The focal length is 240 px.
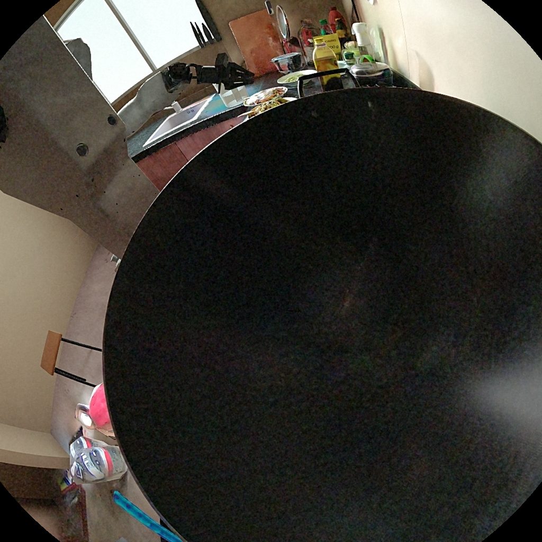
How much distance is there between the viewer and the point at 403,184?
0.234m

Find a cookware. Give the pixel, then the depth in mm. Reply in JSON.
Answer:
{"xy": [370, 71], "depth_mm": 508}

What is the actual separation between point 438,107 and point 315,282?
0.255 m

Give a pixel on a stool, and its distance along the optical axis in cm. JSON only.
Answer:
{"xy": [53, 340], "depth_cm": 109.8}

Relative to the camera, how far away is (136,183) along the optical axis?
0.527m

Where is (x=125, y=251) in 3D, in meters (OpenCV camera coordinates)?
(-0.140, -0.019, 0.198)

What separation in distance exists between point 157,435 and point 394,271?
26.6 cm

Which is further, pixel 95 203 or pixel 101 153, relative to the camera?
pixel 95 203

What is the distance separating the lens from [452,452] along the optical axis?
0.313ft

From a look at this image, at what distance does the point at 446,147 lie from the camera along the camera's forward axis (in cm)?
18.8

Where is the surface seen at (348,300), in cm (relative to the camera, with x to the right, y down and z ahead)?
(8.1, 3.2, 24.0)

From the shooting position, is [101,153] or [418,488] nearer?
[418,488]

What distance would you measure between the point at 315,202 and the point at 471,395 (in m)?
0.257

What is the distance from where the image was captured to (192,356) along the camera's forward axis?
0.615 feet

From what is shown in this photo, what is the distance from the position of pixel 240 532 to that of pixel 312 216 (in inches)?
11.76

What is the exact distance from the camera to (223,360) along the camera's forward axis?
19.6 cm

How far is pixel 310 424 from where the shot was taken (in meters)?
0.160

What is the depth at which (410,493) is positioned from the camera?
0.276 feet

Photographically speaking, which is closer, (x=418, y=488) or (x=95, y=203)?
(x=418, y=488)
